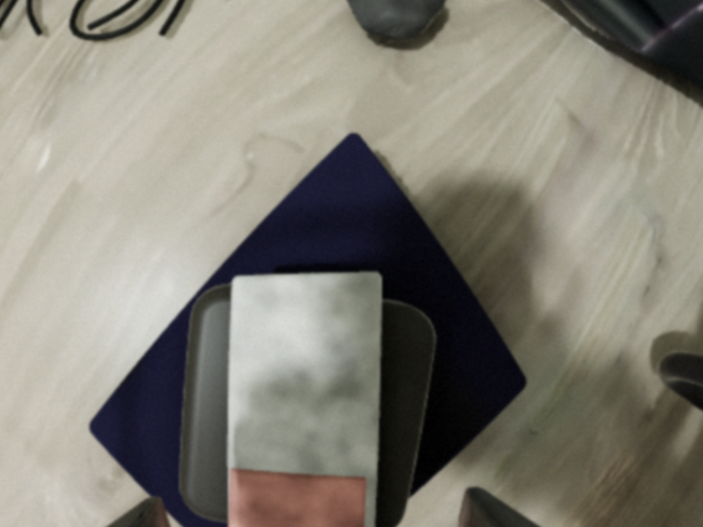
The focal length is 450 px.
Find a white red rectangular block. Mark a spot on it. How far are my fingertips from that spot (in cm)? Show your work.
Where the fingertips would meet: at (310, 522), depth ≈ 9.5 cm
White red rectangular block: at (276, 404), depth ≈ 13.6 cm
Forward = object depth - fingertip depth = 13.6 - 9.5 = 4.1 cm
Right of the fingertips ≈ -1.2 cm
Down from the fingertips ≈ -2.0 cm
Straight-line distance = √(forward² + right² + down²) = √(4.1² + (-1.2)² + (-2.0)²) = 4.7 cm
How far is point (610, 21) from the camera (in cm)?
18.1
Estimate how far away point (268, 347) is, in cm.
13.4
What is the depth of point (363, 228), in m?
0.169
